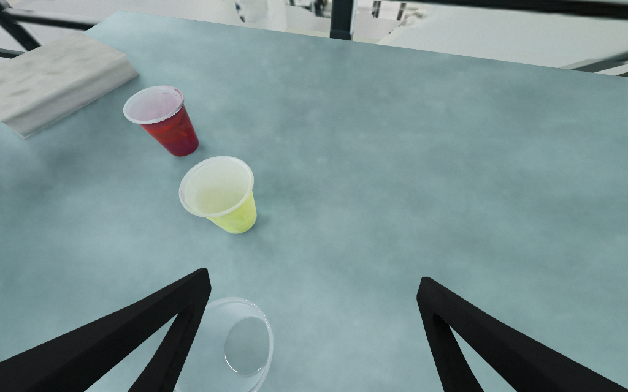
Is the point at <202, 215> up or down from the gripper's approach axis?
down
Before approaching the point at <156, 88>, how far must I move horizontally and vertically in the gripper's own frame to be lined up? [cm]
left 22.6 centimetres, up 8.8 centimetres
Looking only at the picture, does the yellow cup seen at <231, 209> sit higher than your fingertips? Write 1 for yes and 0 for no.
1
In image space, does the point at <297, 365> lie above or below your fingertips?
below
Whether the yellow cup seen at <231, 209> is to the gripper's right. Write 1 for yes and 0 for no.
0
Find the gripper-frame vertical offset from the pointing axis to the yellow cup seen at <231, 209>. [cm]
down 1.9 centimetres
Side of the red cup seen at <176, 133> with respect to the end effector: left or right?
left
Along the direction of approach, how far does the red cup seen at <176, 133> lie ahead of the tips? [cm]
23.6 centimetres
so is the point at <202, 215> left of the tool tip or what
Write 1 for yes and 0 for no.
1
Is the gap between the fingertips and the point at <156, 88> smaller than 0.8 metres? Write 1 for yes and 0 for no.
1
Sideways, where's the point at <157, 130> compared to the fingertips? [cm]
left 21.1 centimetres
